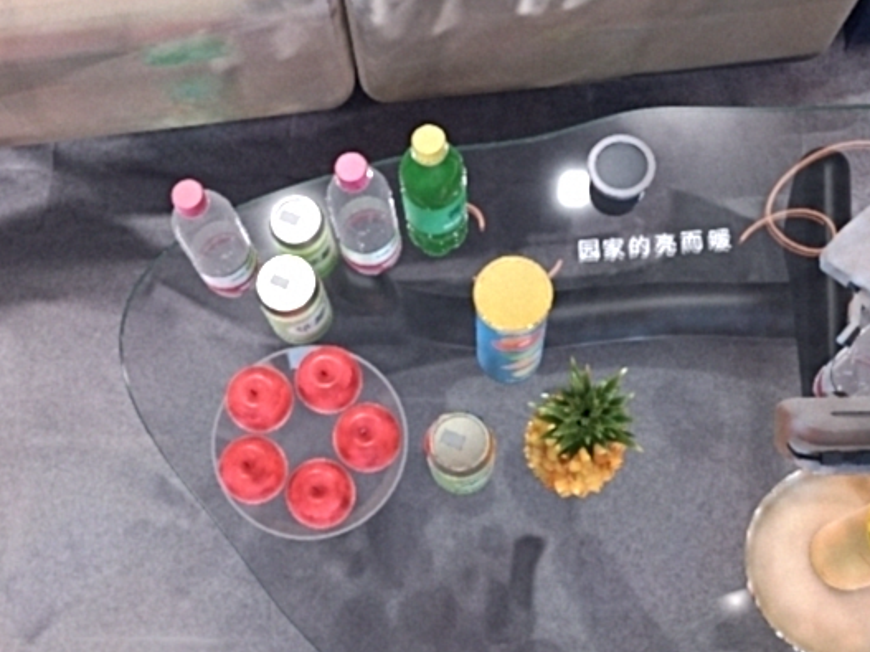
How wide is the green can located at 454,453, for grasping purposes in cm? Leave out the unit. 6.5
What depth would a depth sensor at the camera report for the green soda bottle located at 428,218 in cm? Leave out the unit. 118.4
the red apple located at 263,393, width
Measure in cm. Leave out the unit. 6.9
